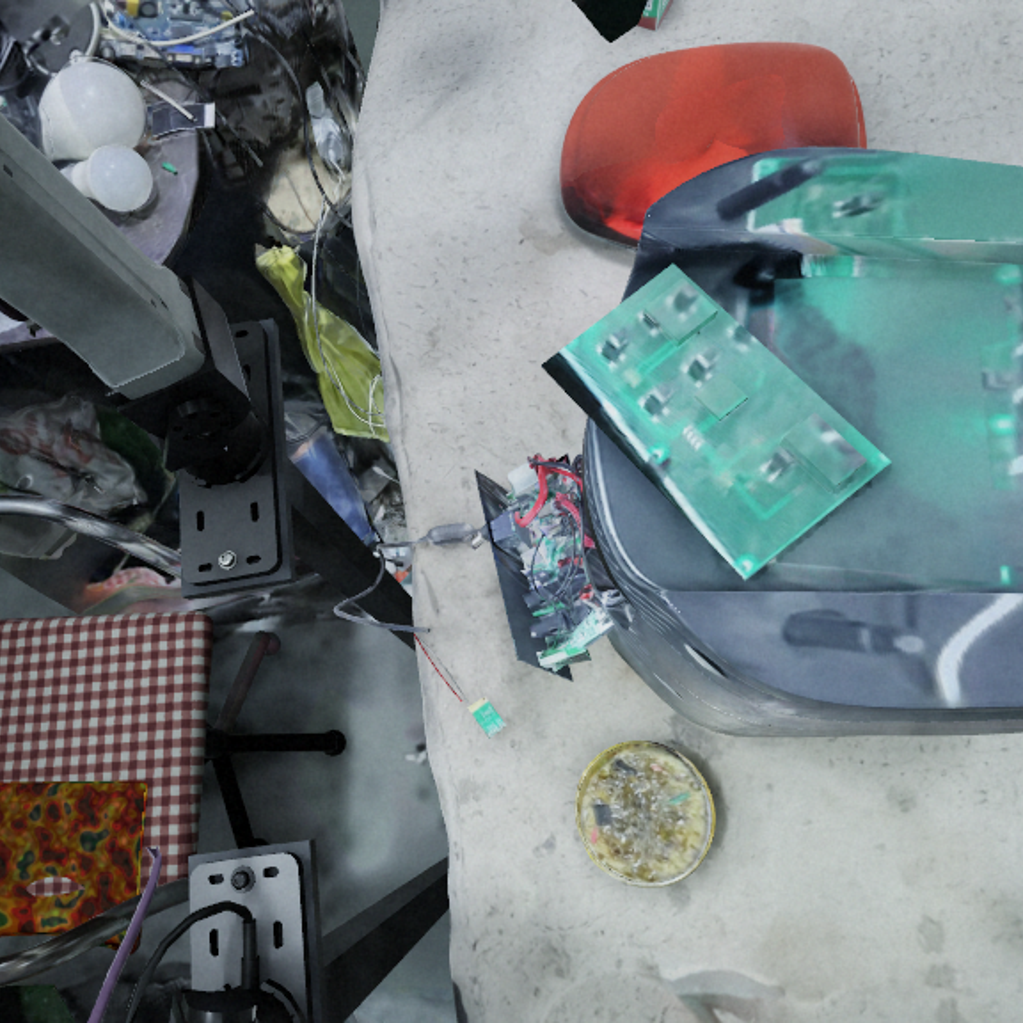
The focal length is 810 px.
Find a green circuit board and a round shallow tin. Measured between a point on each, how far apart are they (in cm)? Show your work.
Green circuit board: pixel (707, 430), depth: about 31.2 cm
Round shallow tin: pixel (647, 805), depth: about 48.0 cm
Gap across the image: about 20.5 cm
Depth gap = 48.0 - 31.2 = 16.8 cm
Straight-line distance = sqrt(gap across the image^2 + depth gap^2) = sqrt(20.5^2 + 16.8^2) = 26.5 cm
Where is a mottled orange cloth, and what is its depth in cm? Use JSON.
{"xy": [107, 821], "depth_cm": 97.4}
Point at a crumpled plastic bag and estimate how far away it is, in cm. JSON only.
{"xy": [32, 437], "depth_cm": 112.1}
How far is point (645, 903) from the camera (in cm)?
48.5
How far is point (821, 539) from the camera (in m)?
0.299
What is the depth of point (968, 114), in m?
0.614
